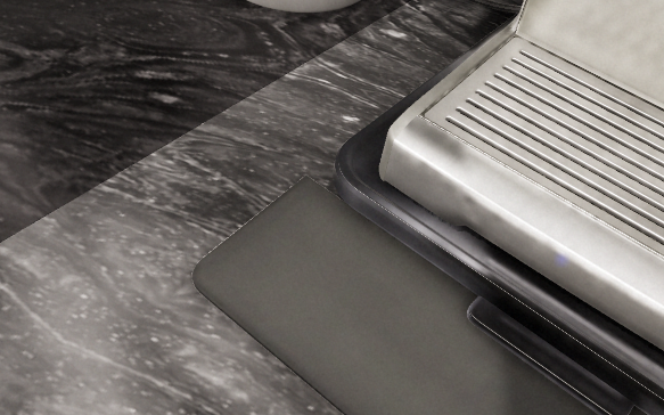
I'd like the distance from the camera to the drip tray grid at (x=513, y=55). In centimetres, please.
The camera sees the drip tray grid at (x=513, y=55) at a depth of 51.5 cm.

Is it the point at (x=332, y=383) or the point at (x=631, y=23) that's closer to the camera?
Looking at the point at (x=332, y=383) and the point at (x=631, y=23), the camera sits closer to the point at (x=332, y=383).

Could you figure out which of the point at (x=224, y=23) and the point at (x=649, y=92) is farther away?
Given the point at (x=224, y=23) and the point at (x=649, y=92), the farther one from the lens is the point at (x=224, y=23).

